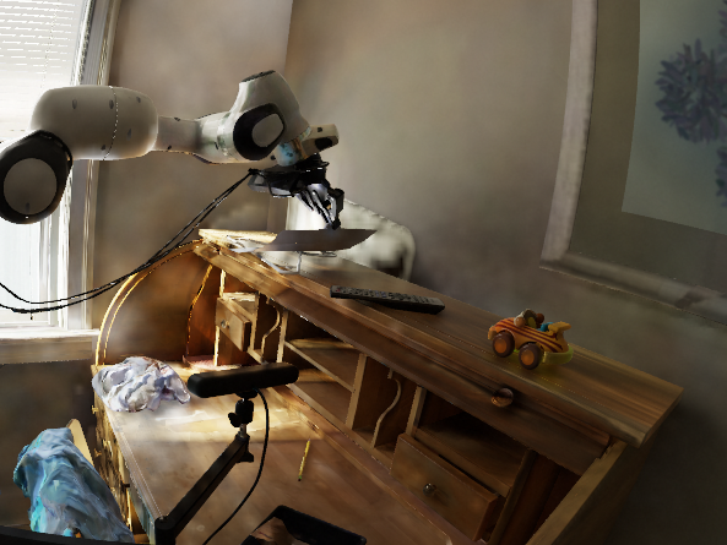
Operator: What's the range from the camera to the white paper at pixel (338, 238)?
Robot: About 1047mm
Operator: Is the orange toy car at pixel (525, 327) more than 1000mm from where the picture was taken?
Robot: No
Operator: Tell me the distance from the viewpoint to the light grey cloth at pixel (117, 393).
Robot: About 992mm
